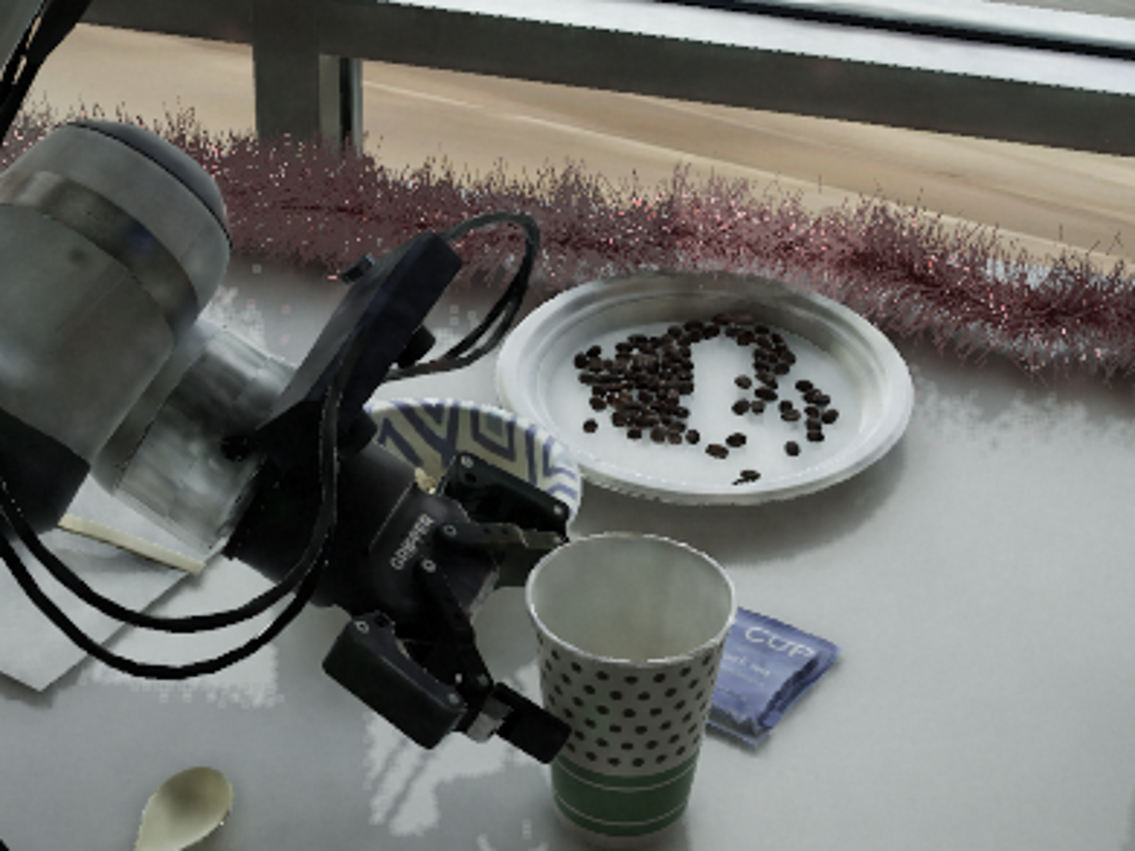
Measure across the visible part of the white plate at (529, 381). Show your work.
True size ≈ 22.2 cm
Edges: (496, 386), (911, 386)
Size in pixels = 911 − 496 = 415 px
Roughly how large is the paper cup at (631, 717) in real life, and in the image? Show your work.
True size ≈ 13.5 cm
Edges: (631, 535), (631, 848)
Size in pixels = 848 − 535 = 313 px
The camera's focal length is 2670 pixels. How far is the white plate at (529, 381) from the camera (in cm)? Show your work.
Distance from the camera = focal length × true size / size in pixels = 2670 × 22.2 / 415 = 142.8 cm
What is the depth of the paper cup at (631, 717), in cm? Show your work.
Distance from the camera = focal length × true size / size in pixels = 2670 × 13.5 / 313 = 115.2 cm
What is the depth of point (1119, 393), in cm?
147.5
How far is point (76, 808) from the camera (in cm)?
115.9
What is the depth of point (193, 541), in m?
1.131
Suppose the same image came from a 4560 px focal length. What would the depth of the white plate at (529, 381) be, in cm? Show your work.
Distance from the camera = focal length × true size / size in pixels = 4560 × 22.2 / 415 = 243.9 cm
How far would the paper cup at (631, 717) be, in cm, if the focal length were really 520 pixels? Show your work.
Distance from the camera = focal length × true size / size in pixels = 520 × 13.5 / 313 = 22.4 cm
